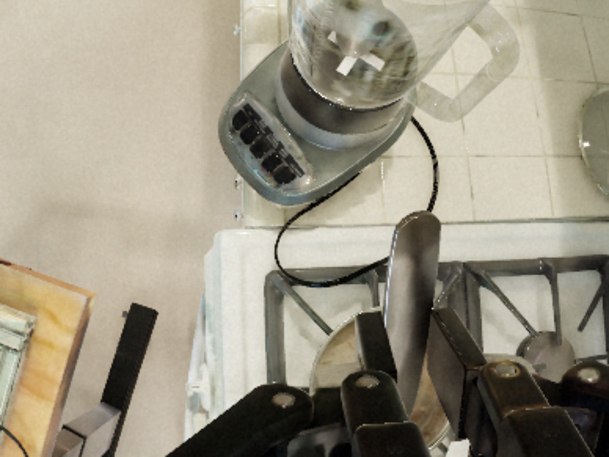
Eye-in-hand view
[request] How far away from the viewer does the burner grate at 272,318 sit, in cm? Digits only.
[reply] 61.8
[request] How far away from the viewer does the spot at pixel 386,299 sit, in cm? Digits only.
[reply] 15.5
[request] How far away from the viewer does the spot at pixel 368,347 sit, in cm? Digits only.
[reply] 14.1
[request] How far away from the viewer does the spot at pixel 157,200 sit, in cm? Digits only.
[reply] 153.8
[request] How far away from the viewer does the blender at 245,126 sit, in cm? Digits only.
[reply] 56.5
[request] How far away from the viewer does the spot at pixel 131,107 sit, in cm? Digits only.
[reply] 157.2
